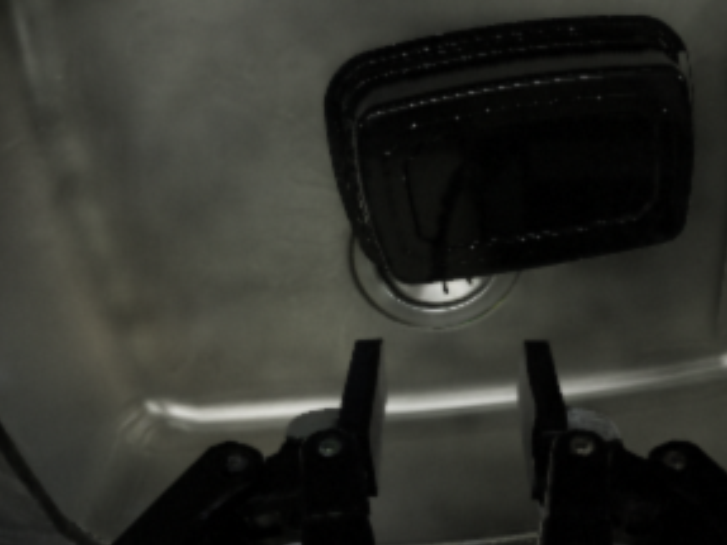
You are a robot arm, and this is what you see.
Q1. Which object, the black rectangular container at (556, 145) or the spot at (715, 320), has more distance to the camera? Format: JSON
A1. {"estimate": "spot at (715, 320)"}

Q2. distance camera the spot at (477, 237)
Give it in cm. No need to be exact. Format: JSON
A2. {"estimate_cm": 33}

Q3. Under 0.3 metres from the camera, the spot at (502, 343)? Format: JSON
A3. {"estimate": false}

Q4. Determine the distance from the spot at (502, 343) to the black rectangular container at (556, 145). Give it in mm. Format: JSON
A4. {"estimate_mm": 174}

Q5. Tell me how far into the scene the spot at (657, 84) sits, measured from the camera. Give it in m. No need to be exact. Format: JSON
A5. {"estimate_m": 0.27}

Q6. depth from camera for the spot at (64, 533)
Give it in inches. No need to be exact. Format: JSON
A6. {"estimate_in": 14}

